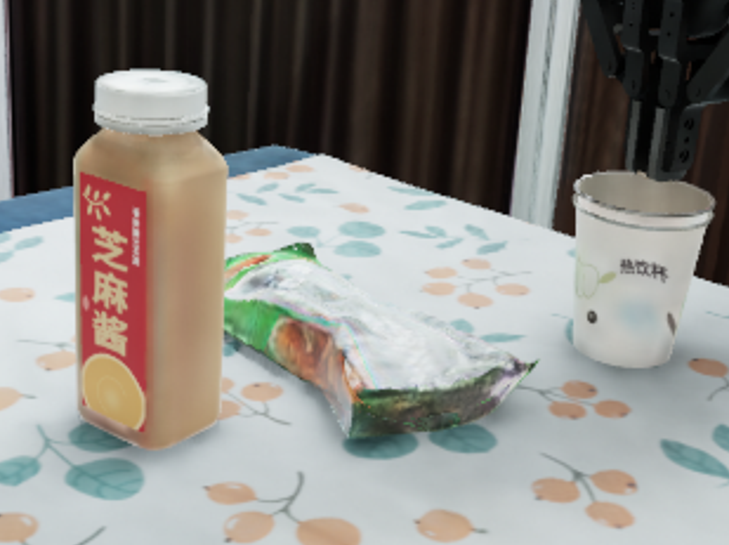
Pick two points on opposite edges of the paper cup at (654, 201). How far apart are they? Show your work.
Actual size ≈ 6.8 cm
Endpoints: (573, 189), (709, 210)
Size in the image = √((709 - 573)² + (210 - 189)²) = 138 px
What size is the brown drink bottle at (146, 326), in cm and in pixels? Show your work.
Actual size ≈ 13.5 cm
Endpoints: (143, 448), (151, 134)
Size in the image = √((151 - 143)² + (448 - 134)²) = 314 px
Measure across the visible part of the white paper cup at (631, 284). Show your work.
Actual size ≈ 5.8 cm
Endpoints: (573, 277), (688, 291)
Size in the image = √((688 - 573)² + (291 - 277)²) = 116 px
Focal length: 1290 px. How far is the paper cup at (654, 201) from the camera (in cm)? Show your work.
Depth = focal length × actual size / size in the image = 1290 × 6.8 / 138 = 63.6 cm
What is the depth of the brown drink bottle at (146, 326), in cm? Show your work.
Depth = focal length × actual size / size in the image = 1290 × 13.5 / 314 = 55.5 cm
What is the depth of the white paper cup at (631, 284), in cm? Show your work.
Depth = focal length × actual size / size in the image = 1290 × 5.8 / 116 = 64.5 cm
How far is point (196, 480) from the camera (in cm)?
53.3
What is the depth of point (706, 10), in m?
0.594
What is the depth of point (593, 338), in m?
0.670
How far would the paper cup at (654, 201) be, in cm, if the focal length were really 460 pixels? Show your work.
Depth = focal length × actual size / size in the image = 460 × 6.8 / 138 = 22.7 cm
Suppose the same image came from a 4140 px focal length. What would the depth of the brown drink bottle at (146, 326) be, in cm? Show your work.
Depth = focal length × actual size / size in the image = 4140 × 13.5 / 314 = 178.0 cm
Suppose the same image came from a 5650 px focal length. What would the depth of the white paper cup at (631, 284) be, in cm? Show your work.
Depth = focal length × actual size / size in the image = 5650 × 5.8 / 116 = 282.5 cm
